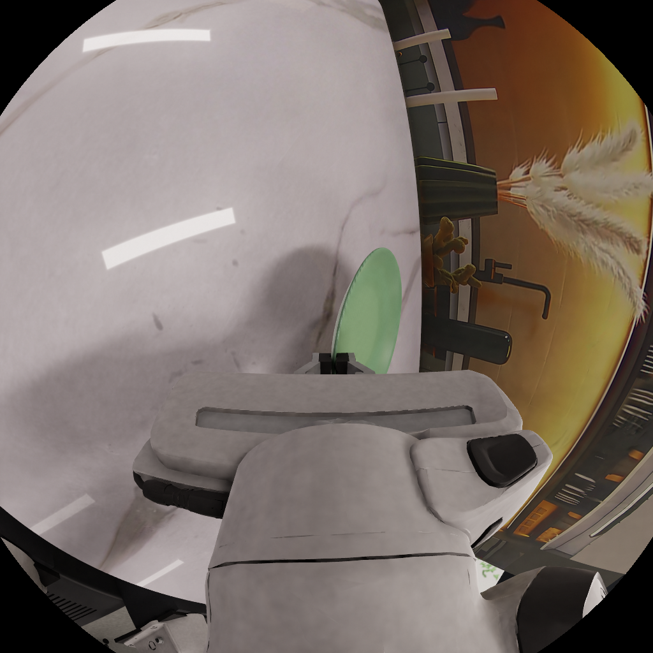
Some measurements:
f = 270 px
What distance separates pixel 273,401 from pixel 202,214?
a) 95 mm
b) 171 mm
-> b
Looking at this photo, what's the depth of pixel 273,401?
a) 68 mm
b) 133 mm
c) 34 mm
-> b
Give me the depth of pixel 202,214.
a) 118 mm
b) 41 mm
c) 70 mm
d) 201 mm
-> d
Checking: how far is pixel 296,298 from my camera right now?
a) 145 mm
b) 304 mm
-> b
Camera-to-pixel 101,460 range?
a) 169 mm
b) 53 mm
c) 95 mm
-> a
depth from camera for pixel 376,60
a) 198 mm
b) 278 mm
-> b
